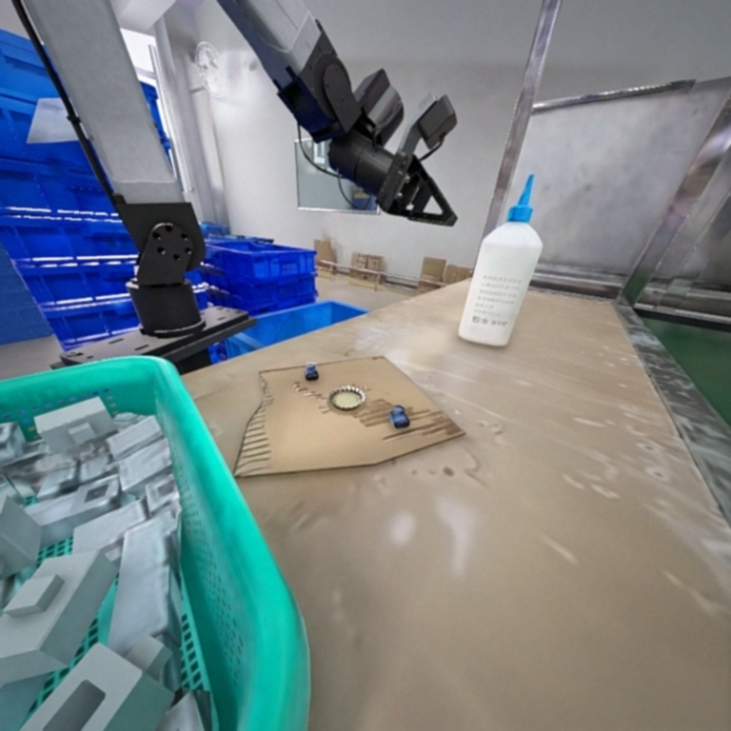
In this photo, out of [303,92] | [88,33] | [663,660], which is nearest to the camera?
[663,660]

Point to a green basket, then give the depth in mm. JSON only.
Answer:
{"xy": [277, 659], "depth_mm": 55}

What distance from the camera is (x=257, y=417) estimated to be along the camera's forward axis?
199 mm

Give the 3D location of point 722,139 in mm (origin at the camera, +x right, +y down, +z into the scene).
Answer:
(719, -455, 498)

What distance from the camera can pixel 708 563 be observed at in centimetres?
13.0

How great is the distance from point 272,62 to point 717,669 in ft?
1.798

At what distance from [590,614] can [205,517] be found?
0.167 meters

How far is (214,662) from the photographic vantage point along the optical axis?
0.088 metres

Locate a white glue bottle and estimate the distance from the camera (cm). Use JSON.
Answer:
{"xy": [489, 287], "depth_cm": 33.5}

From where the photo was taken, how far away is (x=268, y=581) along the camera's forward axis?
0.219 ft

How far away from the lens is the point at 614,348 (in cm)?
39.0

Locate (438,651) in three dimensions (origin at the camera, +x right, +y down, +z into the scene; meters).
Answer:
(0.028, 0.112, 0.096)

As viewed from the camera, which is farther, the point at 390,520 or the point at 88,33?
the point at 88,33

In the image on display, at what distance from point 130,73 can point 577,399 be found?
1.678 feet

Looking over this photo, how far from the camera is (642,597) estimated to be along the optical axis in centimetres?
11.5

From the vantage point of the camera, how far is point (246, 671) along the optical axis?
6.5 centimetres

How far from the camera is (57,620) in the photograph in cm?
7.2

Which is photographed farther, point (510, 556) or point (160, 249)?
point (160, 249)

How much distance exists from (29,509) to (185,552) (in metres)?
0.075
